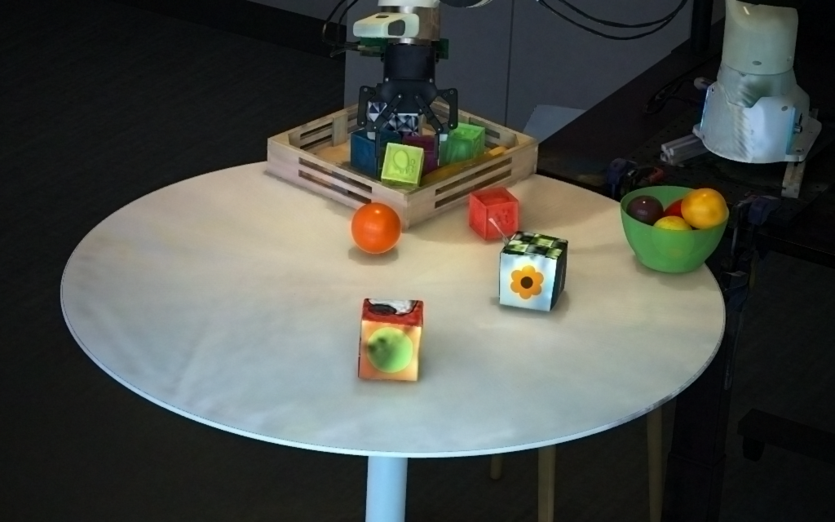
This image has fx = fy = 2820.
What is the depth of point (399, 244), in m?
4.038
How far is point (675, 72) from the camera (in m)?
4.772
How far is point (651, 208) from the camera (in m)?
3.986
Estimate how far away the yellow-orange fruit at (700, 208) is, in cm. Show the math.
Actual size: about 6.2 cm
Endpoints: (682, 215), (724, 201)
Size in the image = sqrt((724 - 682)^2 + (215 - 201)^2) = 44 px
Distance from the camera = focal length * actual size / size in the image = 2820 * 6.2 / 44 = 397.4 cm
